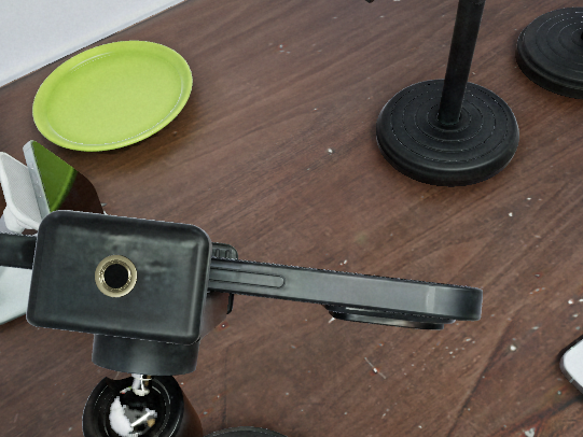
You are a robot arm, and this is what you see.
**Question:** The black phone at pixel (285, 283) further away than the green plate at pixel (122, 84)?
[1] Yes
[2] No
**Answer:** 2

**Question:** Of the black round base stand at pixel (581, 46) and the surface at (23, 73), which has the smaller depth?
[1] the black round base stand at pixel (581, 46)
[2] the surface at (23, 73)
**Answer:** 1

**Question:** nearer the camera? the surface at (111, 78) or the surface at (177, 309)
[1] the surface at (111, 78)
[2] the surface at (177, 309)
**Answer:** 2

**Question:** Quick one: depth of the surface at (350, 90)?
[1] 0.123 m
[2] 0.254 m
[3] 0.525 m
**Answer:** 3

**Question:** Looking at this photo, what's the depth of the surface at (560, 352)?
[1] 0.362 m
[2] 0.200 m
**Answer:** 1

